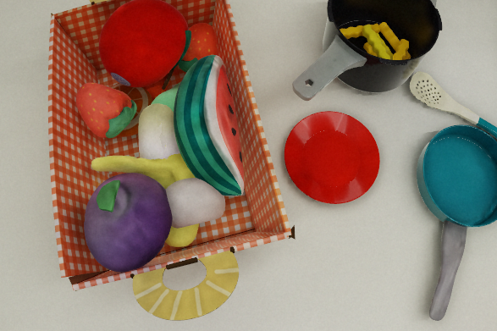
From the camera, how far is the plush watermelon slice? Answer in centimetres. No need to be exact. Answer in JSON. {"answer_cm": 34}
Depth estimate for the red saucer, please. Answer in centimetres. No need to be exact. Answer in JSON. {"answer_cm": 44}
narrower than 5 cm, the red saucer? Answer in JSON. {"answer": false}
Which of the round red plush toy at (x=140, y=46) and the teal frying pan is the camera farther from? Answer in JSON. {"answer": "teal frying pan"}
